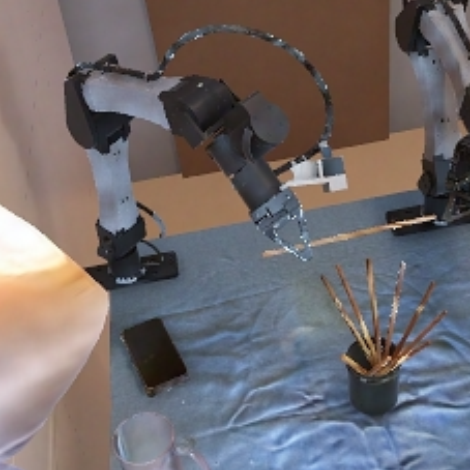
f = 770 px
How far is it from the clear glass mug at column 143, row 446 over to the dark grey chopstick holder at column 382, row 388? 0.362 metres
If I'm looking through this camera, how far away is the dark grey chopstick holder at column 382, row 388? 1.147 metres
How broad is the black smartphone at column 164, row 359? 0.078 metres
How far away from the viewer does the black smartphone at column 164, row 359 sit? 1.331 metres
How far away does the clear glass mug at column 143, row 446 sit from the point where this was shot? 1.126 metres
